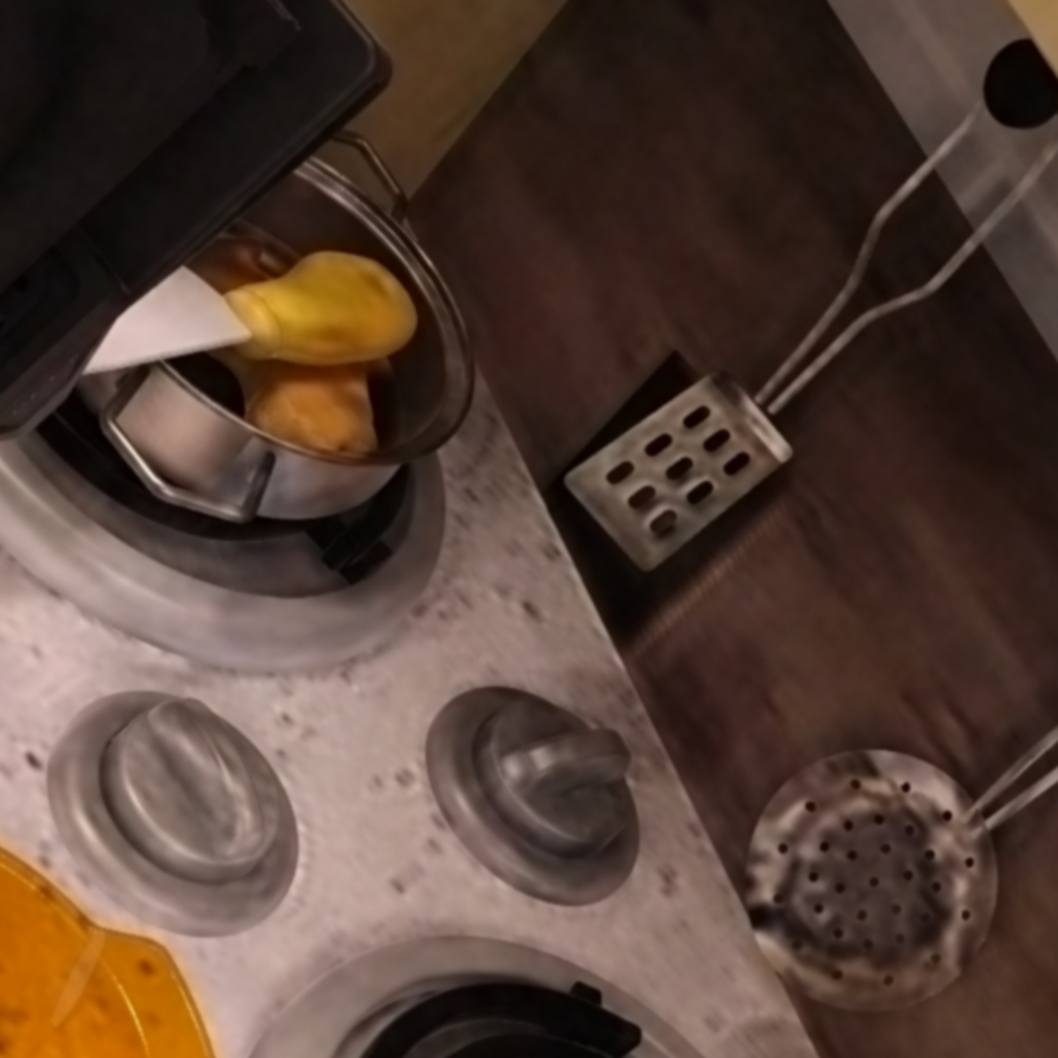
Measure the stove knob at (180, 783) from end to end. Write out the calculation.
Actual size ≈ 3.6 cm
Opposite edges: (125, 728), (258, 862)
Apparent size = sqrt((258 - 125)^2 + (862 - 728)^2) = 189 px
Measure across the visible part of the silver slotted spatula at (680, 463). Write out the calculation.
Actual size ≈ 4.3 cm
Opposite edges: (603, 527), (754, 404)
Apparent size = sqrt((754 - 603)^2 + (527 - 404)^2) = 195 px
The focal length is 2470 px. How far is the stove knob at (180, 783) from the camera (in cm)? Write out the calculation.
Distance = focal length * actual size / apparent size = 2470 * 3.6 / 189 = 47.0 cm
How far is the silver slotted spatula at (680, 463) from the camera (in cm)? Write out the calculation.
Distance = focal length * actual size / apparent size = 2470 * 4.3 / 195 = 54.5 cm
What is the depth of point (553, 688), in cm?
56.5
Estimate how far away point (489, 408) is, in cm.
62.0
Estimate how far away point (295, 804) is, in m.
0.501
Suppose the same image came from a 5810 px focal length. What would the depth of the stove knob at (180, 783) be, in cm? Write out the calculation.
Distance = focal length * actual size / apparent size = 5810 * 3.6 / 189 = 110.7 cm
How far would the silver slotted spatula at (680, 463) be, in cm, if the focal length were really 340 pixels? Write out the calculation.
Distance = focal length * actual size / apparent size = 340 * 4.3 / 195 = 7.5 cm
